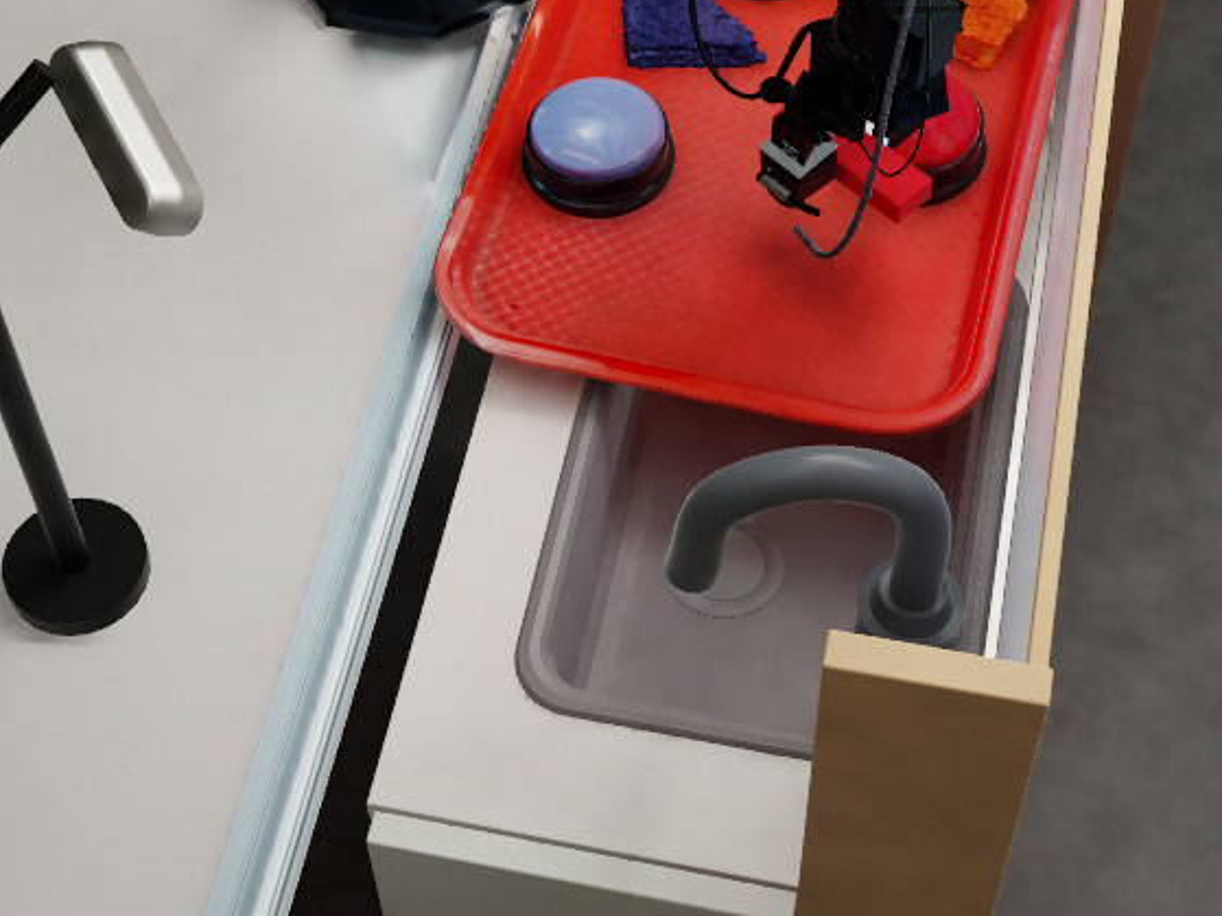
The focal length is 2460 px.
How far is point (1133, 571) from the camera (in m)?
2.006
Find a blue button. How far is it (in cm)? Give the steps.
Pixel: (630, 156)
Edge pixels: (522, 147), (674, 147)
Span in the image = 674 - 522 = 152 px
Physical span ≈ 8.2 cm
Depth = focal length × physical span / span in the image = 2460 × 8.2 / 152 = 132.7 cm
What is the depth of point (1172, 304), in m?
2.164
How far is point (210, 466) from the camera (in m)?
1.222
